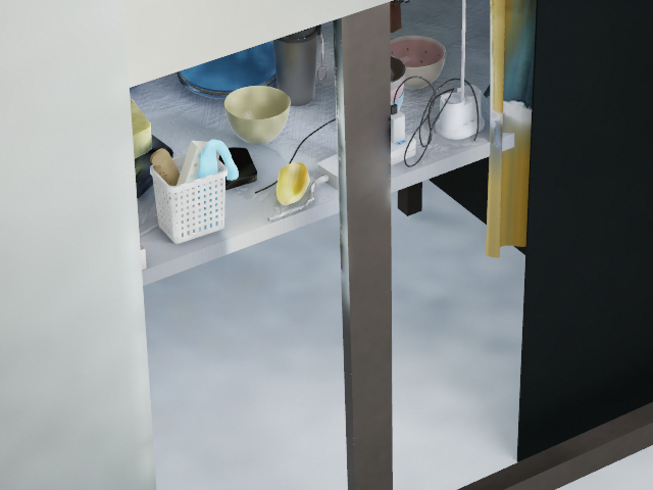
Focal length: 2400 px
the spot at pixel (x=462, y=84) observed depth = 4.27 metres
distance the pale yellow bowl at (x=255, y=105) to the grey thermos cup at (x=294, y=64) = 0.10 metres
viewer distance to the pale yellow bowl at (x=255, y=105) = 4.34 metres
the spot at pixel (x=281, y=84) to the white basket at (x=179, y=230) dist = 0.48 metres
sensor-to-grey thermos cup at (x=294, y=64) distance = 4.34 metres
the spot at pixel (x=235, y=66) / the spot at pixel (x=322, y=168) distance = 0.40 metres
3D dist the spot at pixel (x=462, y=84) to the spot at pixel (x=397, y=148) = 0.17 metres
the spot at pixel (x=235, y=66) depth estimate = 4.49 metres
